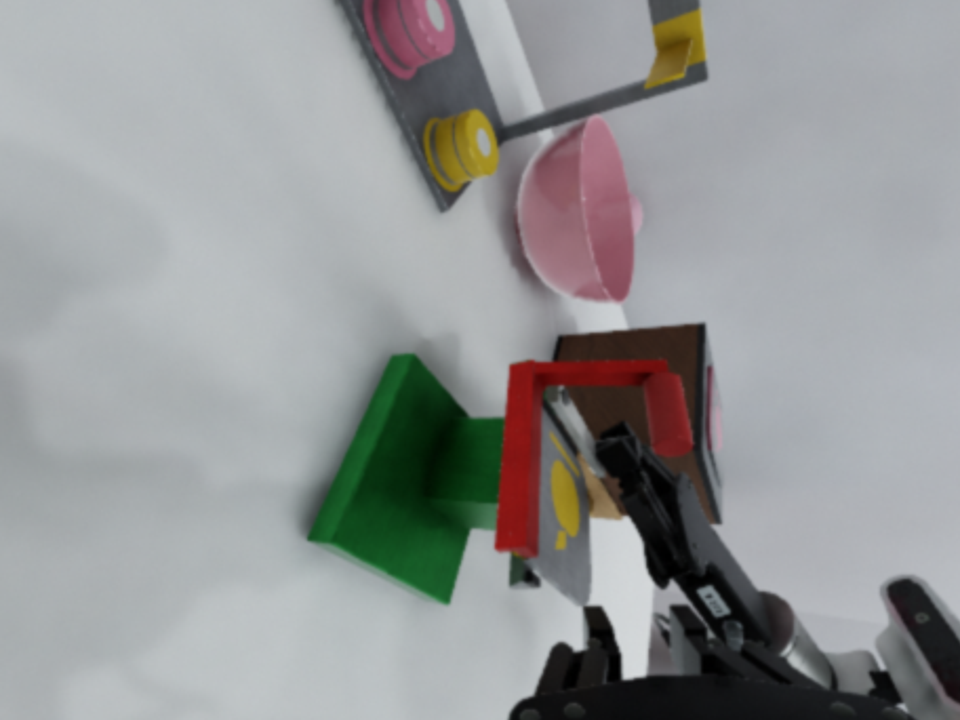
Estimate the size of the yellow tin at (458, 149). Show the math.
True span ≈ 4.2 cm
Edge pixels: (432, 158), (494, 137)
Apparent span = √((494 - 432)² + (158 - 137)²) = 65 px
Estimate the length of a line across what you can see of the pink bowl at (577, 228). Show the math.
True span ≈ 12.8 cm
Edge pixels: (573, 124), (573, 298)
Apparent span = 298 - 124 = 174 px
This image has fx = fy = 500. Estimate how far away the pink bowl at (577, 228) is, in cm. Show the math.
Distance from the camera = focal length × true span / apparent span = 500 × 12.8 / 174 = 36.8 cm
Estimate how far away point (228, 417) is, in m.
0.187
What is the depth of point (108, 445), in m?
0.153
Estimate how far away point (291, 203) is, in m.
0.218
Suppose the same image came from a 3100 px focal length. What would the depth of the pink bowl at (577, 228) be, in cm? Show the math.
Distance from the camera = focal length × true span / apparent span = 3100 × 12.8 / 174 = 228.0 cm
